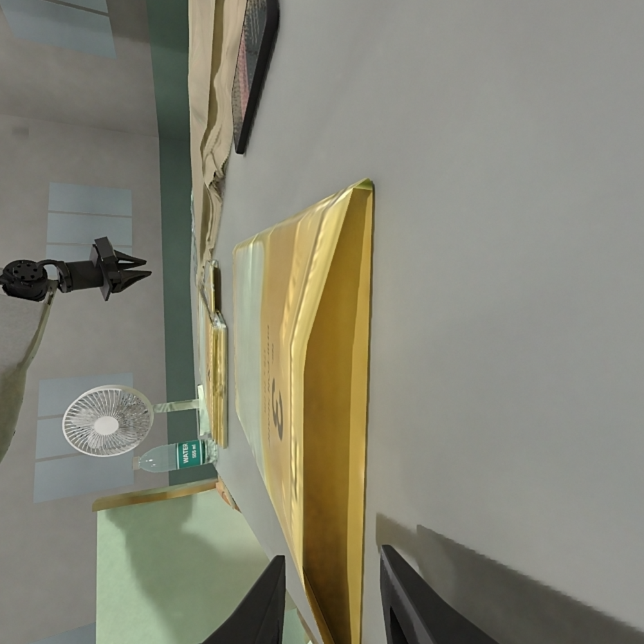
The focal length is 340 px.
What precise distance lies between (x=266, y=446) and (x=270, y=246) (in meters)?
0.156

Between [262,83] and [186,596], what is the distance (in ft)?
3.465

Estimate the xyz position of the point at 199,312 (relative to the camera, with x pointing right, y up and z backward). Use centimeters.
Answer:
(-31.3, 2.3, -88.0)

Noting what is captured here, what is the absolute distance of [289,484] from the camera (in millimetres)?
173

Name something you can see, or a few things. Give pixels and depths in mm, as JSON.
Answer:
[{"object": "black phone", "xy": [257, 26], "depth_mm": 271}, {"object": "gold bag", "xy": [282, 279], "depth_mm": 211}, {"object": "water bottle", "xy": [204, 453], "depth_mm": 872}, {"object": "beige cloth", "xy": [200, 48], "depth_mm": 480}]

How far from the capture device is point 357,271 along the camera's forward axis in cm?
15.1

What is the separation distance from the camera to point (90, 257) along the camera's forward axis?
74.2cm

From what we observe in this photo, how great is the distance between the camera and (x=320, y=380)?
7.76 inches

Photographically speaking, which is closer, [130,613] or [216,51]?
[216,51]

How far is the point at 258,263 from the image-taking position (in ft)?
0.961

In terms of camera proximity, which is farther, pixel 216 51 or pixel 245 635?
pixel 216 51

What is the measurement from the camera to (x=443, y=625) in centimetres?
6.3

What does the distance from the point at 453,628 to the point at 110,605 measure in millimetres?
1047

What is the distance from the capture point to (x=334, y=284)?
17.4 cm

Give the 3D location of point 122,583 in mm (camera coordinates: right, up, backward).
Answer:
(-457, -600, -793)

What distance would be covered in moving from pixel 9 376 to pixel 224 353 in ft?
1.151

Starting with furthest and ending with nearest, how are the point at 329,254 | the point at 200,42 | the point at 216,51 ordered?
1. the point at 200,42
2. the point at 216,51
3. the point at 329,254

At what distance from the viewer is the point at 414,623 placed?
0.225ft
